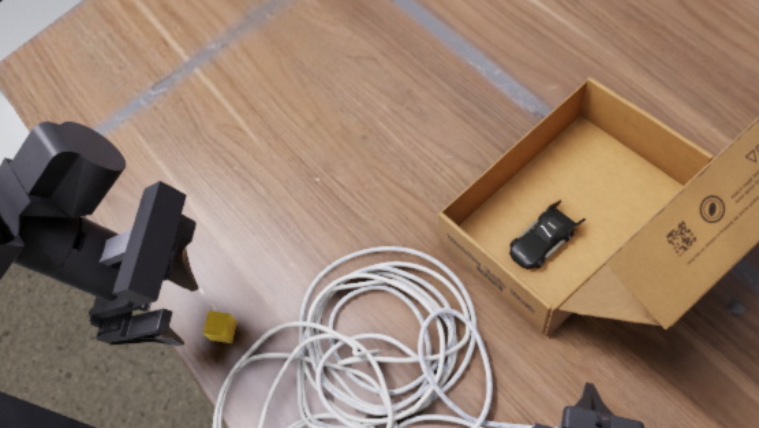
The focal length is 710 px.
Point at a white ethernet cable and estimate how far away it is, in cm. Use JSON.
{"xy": [305, 339], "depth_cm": 70.9}
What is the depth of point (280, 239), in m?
0.772
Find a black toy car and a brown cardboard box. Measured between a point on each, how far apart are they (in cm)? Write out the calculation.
Black toy car: at (542, 242), depth ≈ 68.2 cm
Brown cardboard box: at (594, 160), depth ≈ 71.3 cm
Gap across the image ≈ 10.5 cm
Depth gap = 71.3 - 68.2 = 3.1 cm
Total distance = sqrt(gap across the image^2 + depth gap^2) = sqrt(10.5^2 + 3.1^2) = 10.9 cm
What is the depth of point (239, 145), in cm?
83.4
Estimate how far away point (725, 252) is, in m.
0.468
